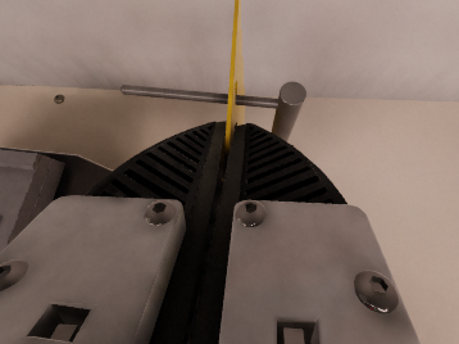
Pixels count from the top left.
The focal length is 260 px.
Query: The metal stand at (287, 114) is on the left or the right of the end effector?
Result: Right.
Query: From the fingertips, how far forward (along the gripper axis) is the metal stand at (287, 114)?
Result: Approximately 0.9 centimetres.
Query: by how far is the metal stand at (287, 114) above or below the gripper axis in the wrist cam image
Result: 1.0 centimetres up.
